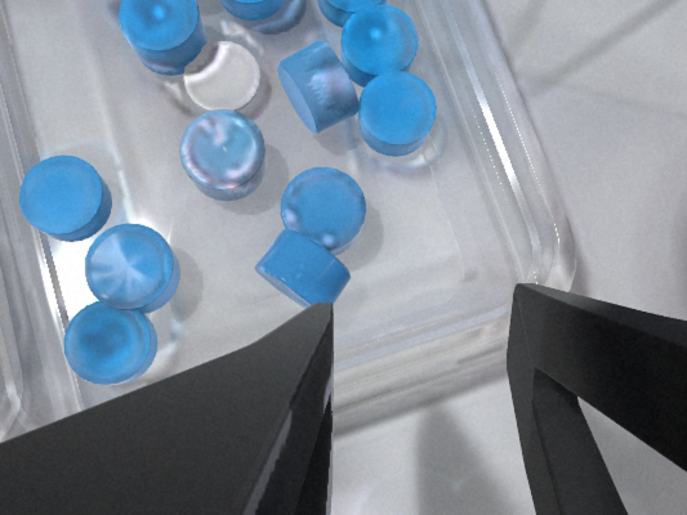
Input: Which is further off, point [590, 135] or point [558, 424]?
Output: Point [590, 135]
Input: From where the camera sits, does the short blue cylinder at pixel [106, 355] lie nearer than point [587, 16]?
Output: Yep
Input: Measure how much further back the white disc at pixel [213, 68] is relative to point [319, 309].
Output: Around 8.2 centimetres
